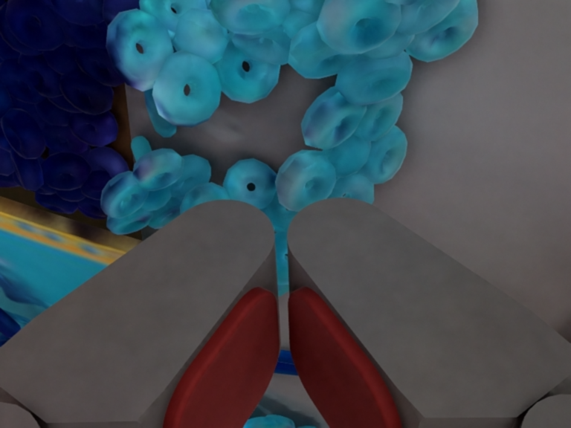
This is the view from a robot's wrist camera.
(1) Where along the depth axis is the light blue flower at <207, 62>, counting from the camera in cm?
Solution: ~12.9 centimetres
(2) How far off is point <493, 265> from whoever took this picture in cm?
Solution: ~17.7 centimetres
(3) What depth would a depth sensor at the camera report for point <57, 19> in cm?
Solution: ~15.0 centimetres
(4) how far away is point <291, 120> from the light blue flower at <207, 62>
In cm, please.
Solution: ~3.9 centimetres
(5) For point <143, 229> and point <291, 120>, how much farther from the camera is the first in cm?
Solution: ~6.3 centimetres
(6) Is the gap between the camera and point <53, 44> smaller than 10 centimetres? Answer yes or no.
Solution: no
